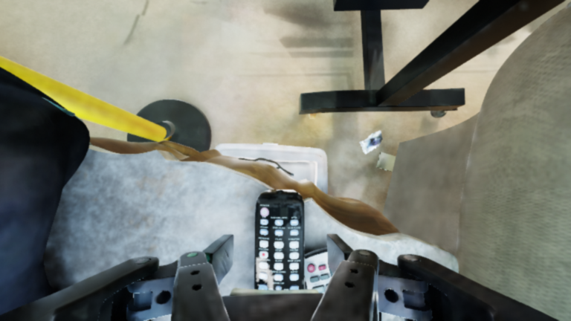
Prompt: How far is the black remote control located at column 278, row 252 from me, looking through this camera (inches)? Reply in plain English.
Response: The camera is 6.2 inches from the black remote control located at column 278, row 252.

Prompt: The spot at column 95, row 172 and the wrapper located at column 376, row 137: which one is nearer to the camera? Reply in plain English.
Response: It looks like the spot at column 95, row 172 is nearer.

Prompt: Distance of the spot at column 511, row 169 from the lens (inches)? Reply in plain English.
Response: About 6.7 inches.

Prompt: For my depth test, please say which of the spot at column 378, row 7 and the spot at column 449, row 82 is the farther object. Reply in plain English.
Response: The spot at column 449, row 82 is the more distant one.

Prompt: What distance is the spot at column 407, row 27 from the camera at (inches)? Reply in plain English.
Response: The depth is 32.4 inches.

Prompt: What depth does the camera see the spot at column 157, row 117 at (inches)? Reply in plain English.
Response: 28.8 inches.

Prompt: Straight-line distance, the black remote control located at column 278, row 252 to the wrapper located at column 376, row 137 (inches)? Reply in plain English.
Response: Roughly 29.3 inches.

